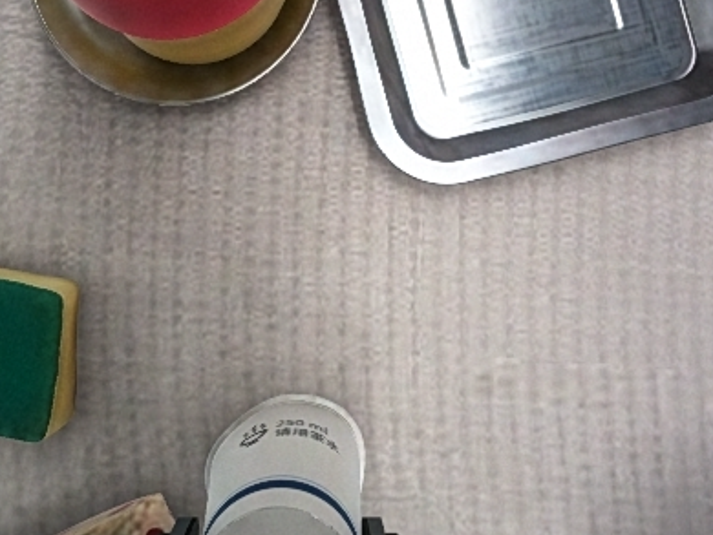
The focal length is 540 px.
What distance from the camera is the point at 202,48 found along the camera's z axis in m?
0.225

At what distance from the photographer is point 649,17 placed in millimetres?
265

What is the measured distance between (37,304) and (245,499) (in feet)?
0.393

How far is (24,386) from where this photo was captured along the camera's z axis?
0.728 feet

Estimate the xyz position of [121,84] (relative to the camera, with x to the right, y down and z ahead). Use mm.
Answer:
(-110, -85, 235)

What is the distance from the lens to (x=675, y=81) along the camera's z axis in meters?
0.268

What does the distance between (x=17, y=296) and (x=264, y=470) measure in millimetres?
127

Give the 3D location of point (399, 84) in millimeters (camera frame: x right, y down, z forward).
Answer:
(19, -88, 253)

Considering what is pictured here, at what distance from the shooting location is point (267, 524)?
184 millimetres

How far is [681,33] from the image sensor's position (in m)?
0.267

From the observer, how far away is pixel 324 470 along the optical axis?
20.9 cm

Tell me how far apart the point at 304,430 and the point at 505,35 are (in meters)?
0.205

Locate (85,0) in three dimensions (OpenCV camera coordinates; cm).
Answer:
(-9.2, -9.0, 16.7)

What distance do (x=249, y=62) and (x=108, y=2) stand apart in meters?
0.089

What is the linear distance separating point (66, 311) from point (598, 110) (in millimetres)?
260

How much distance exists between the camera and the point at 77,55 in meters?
0.232

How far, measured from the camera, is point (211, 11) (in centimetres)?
17.9
